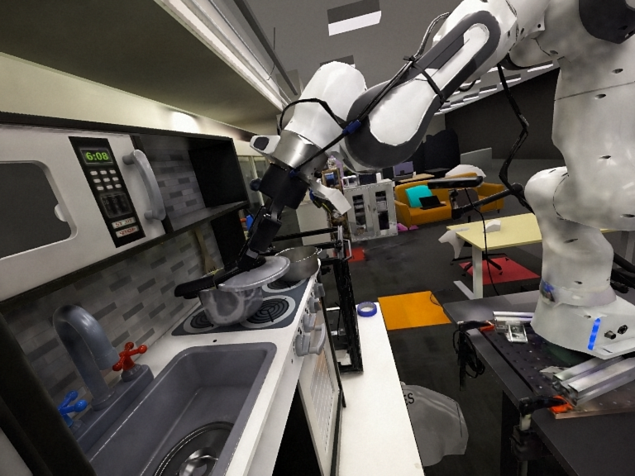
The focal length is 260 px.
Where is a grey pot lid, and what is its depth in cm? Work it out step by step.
Pixel: (235, 278)
Edges: (175, 288), (290, 265)
Apparent span = sqrt((290 - 175)**2 + (288 - 265)**2) = 117 px
Physical span ~ 19.1 cm
Depth = focal length * physical span / apparent span = 260 * 19.1 / 117 = 42.4 cm
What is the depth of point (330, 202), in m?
0.413
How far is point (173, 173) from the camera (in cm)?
62.0
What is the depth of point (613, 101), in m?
0.443
